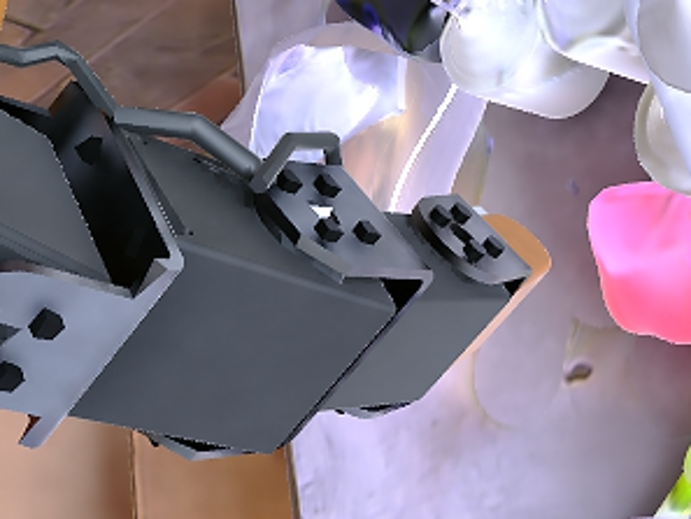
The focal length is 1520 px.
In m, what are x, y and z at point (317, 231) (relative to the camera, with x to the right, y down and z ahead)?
(-0.004, -0.004, 0.215)

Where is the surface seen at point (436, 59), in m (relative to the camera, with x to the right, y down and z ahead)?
(0.028, -0.061, 0.464)

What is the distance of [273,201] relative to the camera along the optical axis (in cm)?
21.4

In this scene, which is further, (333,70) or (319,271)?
(333,70)

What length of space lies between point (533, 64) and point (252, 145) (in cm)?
11.3

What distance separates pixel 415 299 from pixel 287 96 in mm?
257

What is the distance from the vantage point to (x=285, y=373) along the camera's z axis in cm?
22.4

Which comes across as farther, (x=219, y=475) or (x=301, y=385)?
(x=219, y=475)

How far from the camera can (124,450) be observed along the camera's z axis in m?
1.144

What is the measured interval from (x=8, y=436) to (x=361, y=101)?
67.1cm

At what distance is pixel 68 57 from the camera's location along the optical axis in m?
0.212

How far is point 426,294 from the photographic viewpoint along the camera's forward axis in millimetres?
244

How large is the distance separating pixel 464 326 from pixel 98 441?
0.899 metres

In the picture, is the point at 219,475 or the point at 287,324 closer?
the point at 287,324

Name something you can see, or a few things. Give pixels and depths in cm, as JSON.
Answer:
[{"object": "white candle", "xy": [561, 87], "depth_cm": 44.0}, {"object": "pink candle", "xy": [661, 233], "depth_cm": 38.8}]

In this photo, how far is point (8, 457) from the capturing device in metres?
1.070

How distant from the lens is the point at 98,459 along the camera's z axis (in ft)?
3.689

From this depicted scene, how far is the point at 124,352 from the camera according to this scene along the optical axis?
0.676ft
